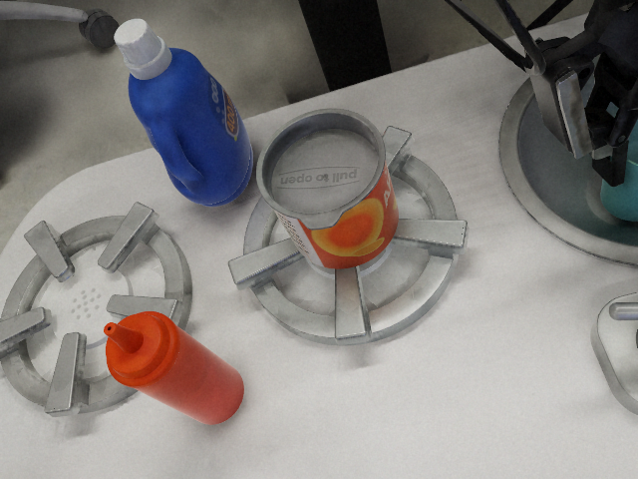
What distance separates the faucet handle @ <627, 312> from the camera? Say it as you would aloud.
two hundred forty-three millimetres
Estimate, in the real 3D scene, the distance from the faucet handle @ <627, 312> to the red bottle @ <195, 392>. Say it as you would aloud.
one hundred ninety-six millimetres
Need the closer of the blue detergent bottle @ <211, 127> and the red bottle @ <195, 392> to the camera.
the red bottle
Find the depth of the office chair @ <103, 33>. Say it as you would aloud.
one thousand two hundred nine millimetres
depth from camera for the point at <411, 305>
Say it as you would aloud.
three hundred twenty-two millimetres
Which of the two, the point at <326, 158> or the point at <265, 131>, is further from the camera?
the point at <265, 131>
